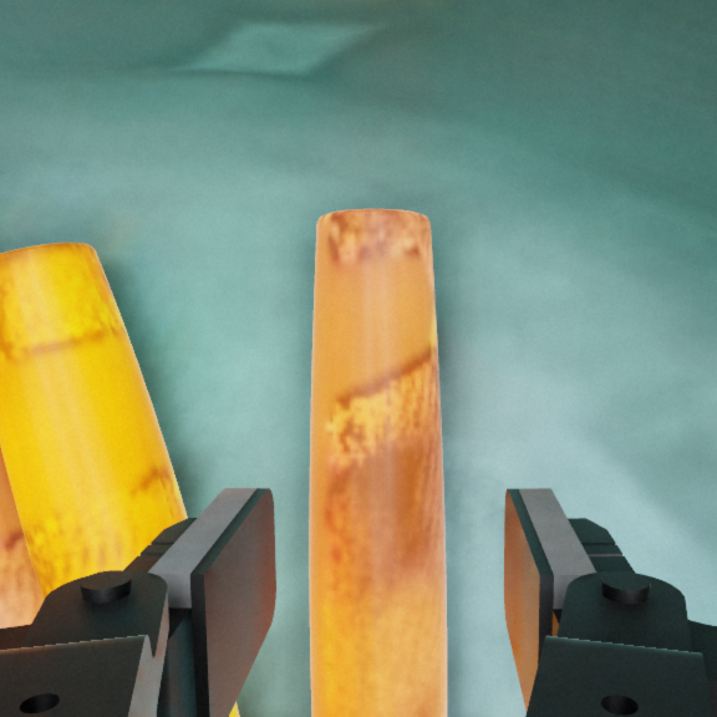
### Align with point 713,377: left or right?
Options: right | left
right

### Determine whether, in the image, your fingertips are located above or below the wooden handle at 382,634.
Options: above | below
above

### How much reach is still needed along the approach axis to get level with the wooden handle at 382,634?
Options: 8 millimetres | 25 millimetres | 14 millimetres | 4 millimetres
25 millimetres

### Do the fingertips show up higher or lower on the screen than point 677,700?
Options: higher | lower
higher

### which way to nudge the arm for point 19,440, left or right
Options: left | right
left

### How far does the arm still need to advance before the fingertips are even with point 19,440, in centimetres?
2.7 centimetres

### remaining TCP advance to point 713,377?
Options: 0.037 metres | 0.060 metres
0.060 metres

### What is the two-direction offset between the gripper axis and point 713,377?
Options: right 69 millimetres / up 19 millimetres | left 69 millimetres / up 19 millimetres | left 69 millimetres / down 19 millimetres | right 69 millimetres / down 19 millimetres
right 69 millimetres / up 19 millimetres

